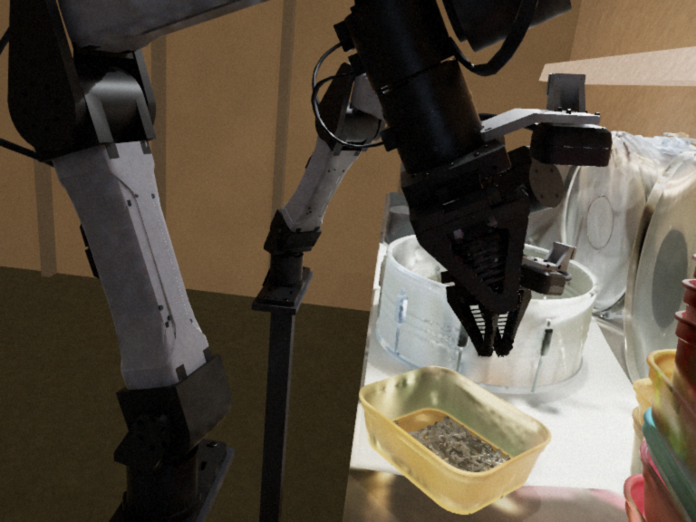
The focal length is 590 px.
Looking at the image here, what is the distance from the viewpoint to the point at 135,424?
0.48 meters

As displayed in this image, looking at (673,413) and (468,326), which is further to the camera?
(468,326)

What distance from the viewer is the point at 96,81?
43.8 centimetres

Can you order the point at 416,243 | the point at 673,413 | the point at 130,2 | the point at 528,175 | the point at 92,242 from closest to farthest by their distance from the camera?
the point at 673,413 → the point at 130,2 → the point at 92,242 → the point at 528,175 → the point at 416,243

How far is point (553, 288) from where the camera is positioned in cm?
61.7

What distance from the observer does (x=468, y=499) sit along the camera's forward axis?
0.57 meters

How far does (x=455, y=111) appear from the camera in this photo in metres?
0.36

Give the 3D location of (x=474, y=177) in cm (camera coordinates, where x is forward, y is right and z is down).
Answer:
(34.6, 7.5, -5.0)

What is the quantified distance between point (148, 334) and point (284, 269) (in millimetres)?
630

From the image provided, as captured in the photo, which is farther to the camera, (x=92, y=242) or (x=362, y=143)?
(x=362, y=143)

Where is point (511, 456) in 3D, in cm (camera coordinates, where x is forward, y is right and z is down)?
(67.1, 18.7, 22.4)

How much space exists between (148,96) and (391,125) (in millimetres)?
228

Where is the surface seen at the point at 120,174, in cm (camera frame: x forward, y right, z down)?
(44.7, -17.4, -6.6)

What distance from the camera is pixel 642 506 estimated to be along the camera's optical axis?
0.42 meters

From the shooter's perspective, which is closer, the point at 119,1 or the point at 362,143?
the point at 119,1

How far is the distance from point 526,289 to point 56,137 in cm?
51.4

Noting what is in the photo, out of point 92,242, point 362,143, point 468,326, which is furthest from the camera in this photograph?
point 362,143

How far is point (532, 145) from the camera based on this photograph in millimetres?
384

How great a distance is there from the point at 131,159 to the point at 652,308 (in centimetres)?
77.6

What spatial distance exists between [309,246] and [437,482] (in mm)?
589

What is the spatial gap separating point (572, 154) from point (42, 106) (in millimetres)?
366

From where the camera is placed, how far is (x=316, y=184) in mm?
968

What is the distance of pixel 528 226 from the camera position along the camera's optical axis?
1.48m
